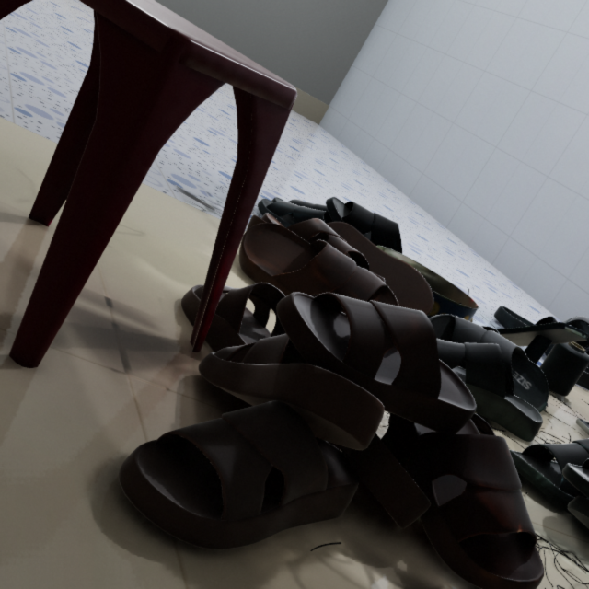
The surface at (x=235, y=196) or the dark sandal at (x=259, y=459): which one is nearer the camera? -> The dark sandal at (x=259, y=459)
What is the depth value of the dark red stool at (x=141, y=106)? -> 77.1 cm
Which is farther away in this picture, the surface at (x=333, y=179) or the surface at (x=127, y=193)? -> The surface at (x=333, y=179)
